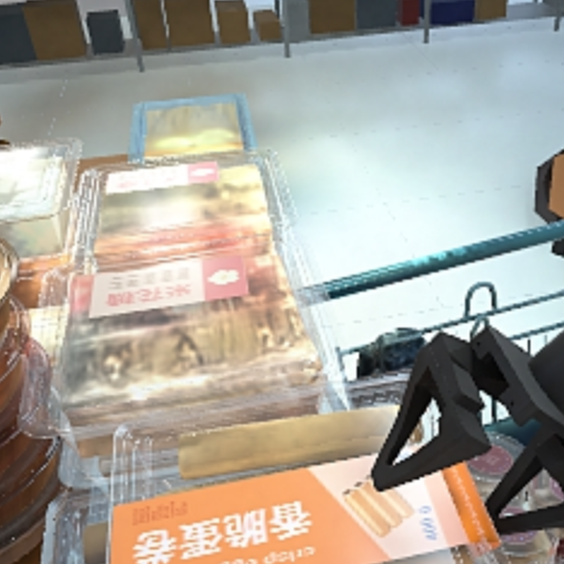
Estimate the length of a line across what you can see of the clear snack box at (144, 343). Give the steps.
True size ~ 24.0 cm
Edges: (22, 389), (322, 279)
Apparent size = sqrt((322 - 22)**2 + (389 - 279)**2) = 320 px
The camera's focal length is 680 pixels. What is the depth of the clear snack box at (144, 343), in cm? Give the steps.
Distance from the camera = focal length * true size / apparent size = 680 * 24.0 / 320 = 51.0 cm
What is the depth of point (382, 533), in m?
0.373
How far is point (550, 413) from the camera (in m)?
0.320
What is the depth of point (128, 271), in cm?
57.3
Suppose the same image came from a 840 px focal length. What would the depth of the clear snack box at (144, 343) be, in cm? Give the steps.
Distance from the camera = focal length * true size / apparent size = 840 * 24.0 / 320 = 63.0 cm
